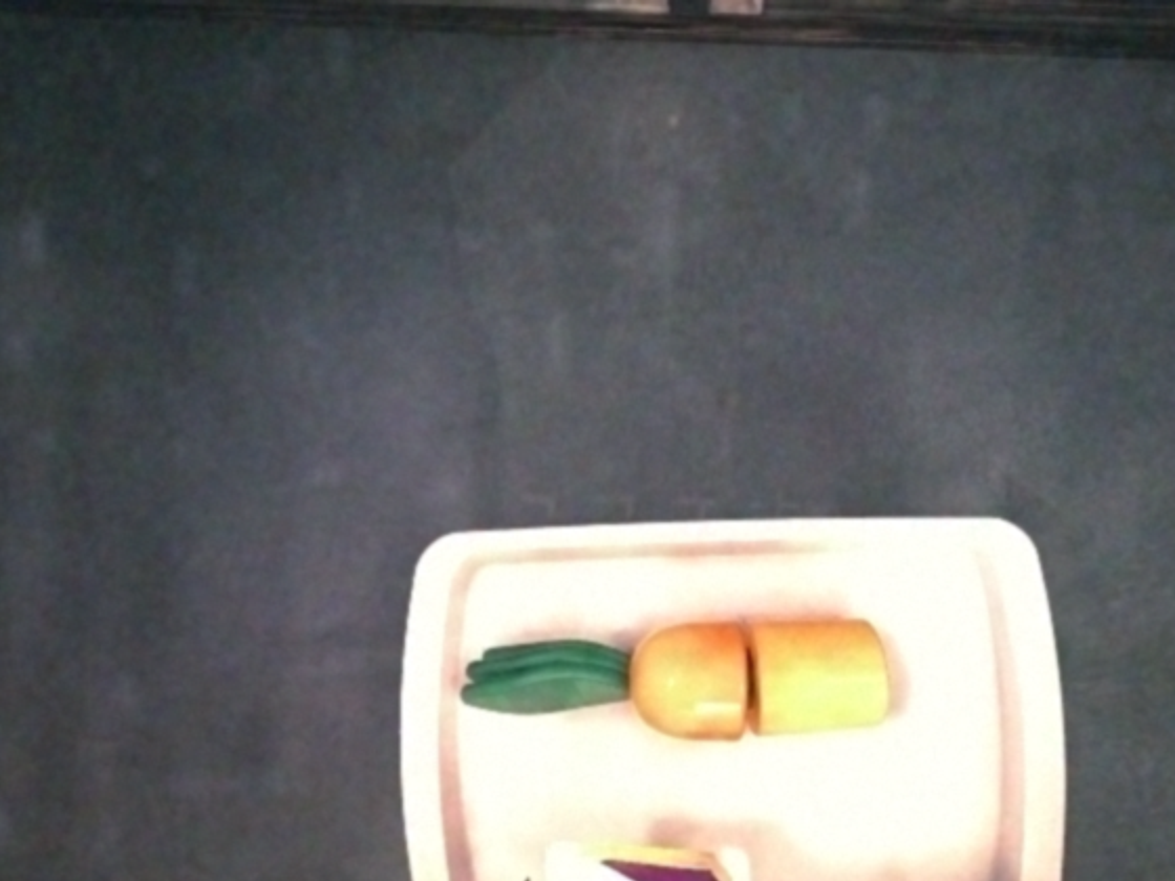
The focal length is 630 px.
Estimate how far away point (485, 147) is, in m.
0.346
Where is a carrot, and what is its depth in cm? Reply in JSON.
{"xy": [768, 674], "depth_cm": 18.7}
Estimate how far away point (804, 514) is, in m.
0.337
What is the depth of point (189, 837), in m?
0.339
